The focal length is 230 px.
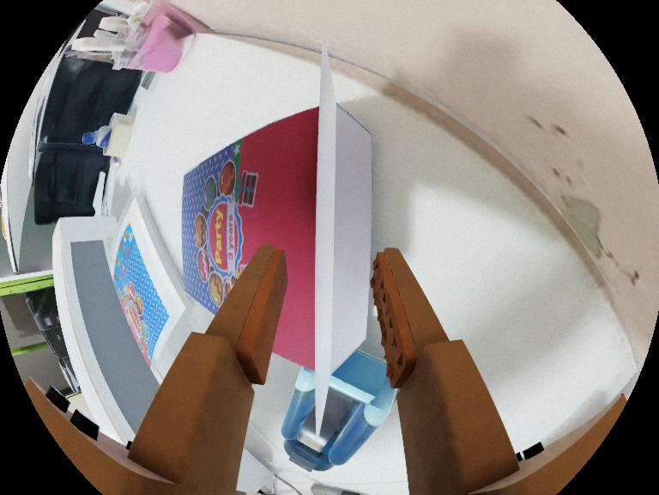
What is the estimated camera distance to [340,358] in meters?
0.11

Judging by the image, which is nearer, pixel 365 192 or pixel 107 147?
pixel 365 192

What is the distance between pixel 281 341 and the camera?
0.11m

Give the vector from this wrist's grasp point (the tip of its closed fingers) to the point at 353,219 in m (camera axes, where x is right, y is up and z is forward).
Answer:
(0.011, 0.019, 0.042)

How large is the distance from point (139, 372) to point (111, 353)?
4.8cm

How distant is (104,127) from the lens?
261 mm

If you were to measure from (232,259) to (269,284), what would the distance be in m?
0.10

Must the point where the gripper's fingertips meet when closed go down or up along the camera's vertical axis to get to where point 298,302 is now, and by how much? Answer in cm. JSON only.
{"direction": "down", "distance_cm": 1.9}

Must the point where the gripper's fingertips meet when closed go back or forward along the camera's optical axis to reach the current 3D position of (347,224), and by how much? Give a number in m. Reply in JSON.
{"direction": "forward", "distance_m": 0.038}

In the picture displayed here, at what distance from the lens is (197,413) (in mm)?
20

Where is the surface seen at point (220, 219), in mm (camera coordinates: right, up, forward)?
(-73, 19, 142)

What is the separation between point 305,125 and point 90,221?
0.50 m

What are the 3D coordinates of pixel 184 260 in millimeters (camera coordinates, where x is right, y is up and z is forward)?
(-146, -13, 200)

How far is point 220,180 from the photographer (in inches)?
5.55

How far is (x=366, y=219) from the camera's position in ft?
0.40

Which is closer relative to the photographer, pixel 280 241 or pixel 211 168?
pixel 280 241

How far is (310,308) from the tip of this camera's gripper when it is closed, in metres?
0.04

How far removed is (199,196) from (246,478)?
13.27 inches

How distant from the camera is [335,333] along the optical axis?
10.1 cm

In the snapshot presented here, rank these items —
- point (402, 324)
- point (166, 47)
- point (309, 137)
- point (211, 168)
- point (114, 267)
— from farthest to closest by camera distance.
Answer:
point (114, 267) → point (166, 47) → point (211, 168) → point (309, 137) → point (402, 324)

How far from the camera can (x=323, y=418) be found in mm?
100

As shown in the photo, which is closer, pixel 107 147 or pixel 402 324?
pixel 402 324

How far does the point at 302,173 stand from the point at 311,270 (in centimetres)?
4.2

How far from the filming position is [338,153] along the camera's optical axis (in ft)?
0.31

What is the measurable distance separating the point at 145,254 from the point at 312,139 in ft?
0.91

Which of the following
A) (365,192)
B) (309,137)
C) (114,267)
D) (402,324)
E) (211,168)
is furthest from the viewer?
(114,267)

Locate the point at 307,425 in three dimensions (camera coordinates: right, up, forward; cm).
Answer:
(-1.2, -9.7, 9.9)
